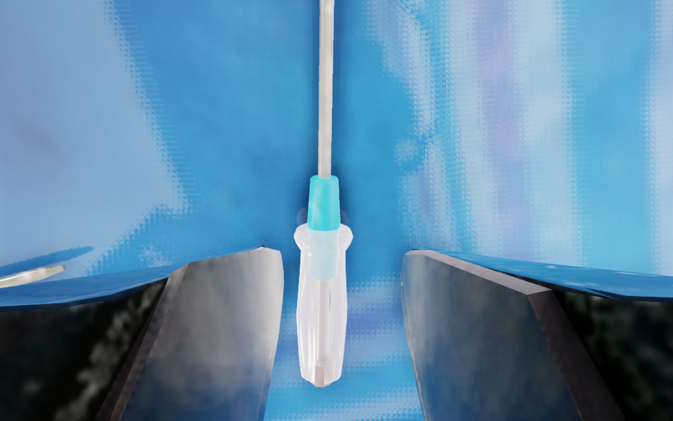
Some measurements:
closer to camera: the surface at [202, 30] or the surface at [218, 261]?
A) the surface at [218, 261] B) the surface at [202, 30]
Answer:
A
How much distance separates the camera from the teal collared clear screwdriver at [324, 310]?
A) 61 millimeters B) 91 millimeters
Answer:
B
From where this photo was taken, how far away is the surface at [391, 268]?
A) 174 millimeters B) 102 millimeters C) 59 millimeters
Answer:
B
